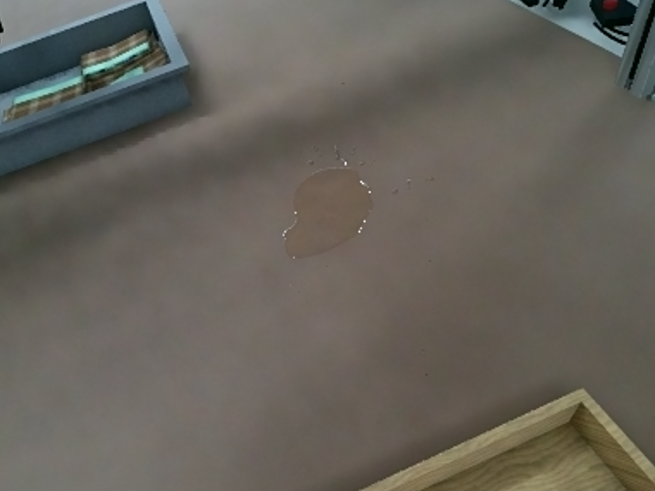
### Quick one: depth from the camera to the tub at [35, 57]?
88.5 cm

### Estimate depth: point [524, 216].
56.4 cm

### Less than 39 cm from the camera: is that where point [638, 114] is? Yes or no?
no

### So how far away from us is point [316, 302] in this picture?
51.5 cm

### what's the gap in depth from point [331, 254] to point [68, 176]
15.2 cm

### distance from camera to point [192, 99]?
80.3 cm

